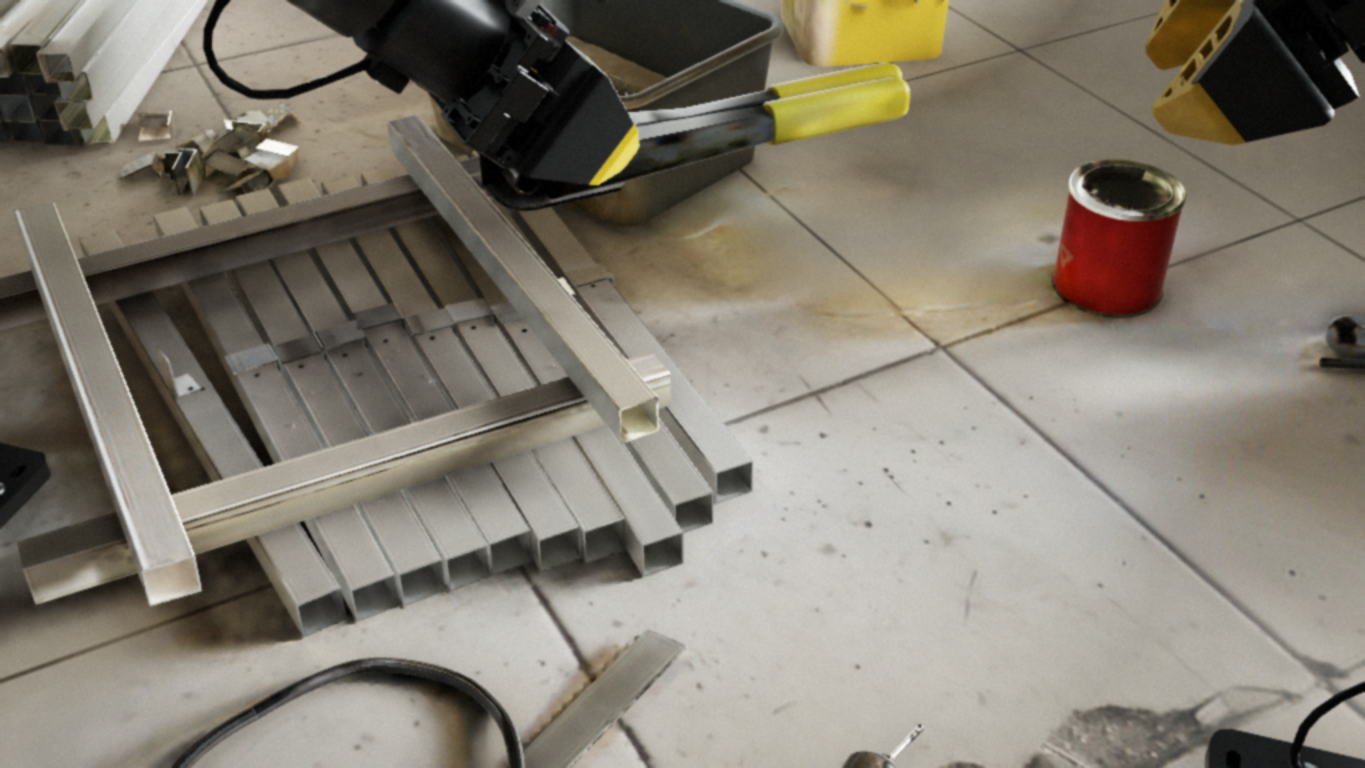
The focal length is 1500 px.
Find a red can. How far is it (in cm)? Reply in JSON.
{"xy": [1133, 274], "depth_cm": 91.8}
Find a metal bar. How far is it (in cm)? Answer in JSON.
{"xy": [137, 314], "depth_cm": 90.3}
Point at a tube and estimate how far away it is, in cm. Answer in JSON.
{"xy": [348, 218], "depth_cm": 95.9}
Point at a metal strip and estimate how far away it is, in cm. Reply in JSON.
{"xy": [651, 662], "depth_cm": 71.2}
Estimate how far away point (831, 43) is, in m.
1.201
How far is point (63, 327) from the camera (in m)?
0.813
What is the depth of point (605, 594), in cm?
75.1
